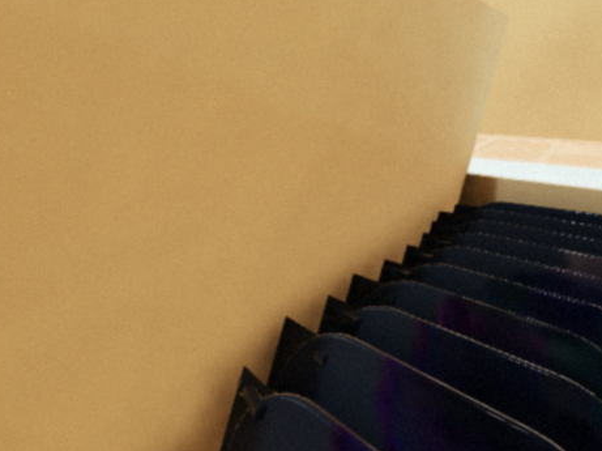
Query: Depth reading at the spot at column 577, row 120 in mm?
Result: About 634 millimetres.
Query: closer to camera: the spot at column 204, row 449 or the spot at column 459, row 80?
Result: The spot at column 204, row 449 is nearer the lens.
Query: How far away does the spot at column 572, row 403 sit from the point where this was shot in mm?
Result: That's 42 millimetres.
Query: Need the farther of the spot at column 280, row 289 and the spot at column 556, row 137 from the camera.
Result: Looks like the spot at column 556, row 137.
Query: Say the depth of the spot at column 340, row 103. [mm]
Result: About 68 millimetres from the camera.
